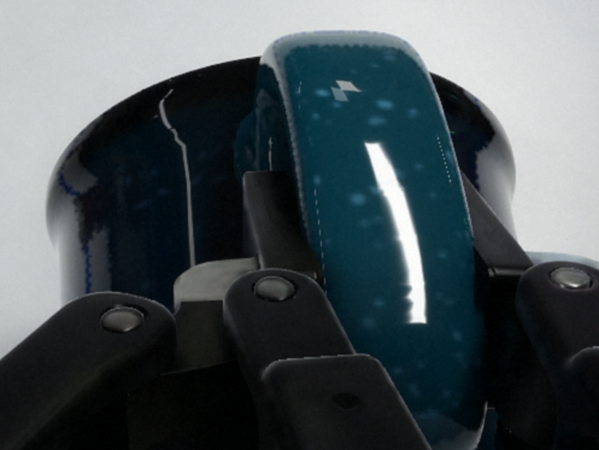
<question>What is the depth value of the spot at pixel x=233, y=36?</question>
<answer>32.7 centimeters</answer>
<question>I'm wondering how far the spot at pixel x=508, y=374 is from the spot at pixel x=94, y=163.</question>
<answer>10.0 centimeters</answer>
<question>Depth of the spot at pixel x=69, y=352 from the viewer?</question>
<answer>11.0 centimeters</answer>
